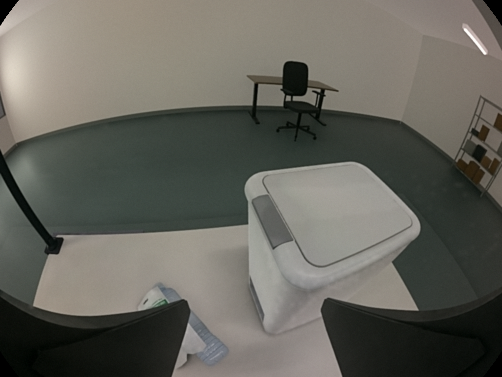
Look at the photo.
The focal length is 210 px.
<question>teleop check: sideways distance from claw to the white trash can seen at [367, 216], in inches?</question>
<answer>It's 5.9 in right.</answer>
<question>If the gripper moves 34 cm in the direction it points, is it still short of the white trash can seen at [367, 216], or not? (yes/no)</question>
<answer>no</answer>
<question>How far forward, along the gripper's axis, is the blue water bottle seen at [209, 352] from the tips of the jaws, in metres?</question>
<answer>About 0.107 m, forward only.</answer>
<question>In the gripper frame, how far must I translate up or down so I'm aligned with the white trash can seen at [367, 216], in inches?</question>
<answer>Move the gripper 1.0 in down.</answer>
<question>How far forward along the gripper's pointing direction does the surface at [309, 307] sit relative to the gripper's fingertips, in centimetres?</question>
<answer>Looks like 10.5 cm.</answer>
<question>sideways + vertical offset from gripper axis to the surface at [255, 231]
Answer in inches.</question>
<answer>Shift 0.1 in right and 2.6 in down.</answer>
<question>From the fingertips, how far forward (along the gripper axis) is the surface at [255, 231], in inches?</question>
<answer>Roughly 7.0 in ahead of the tips.</answer>
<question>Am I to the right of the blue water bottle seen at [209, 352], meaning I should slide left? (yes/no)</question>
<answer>yes</answer>
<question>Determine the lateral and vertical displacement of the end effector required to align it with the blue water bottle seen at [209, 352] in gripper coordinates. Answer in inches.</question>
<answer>Move 3.4 in left and 13.0 in down.</answer>
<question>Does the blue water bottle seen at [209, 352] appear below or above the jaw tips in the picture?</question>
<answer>In the picture, the blue water bottle seen at [209, 352] is below the jaw tips.</answer>
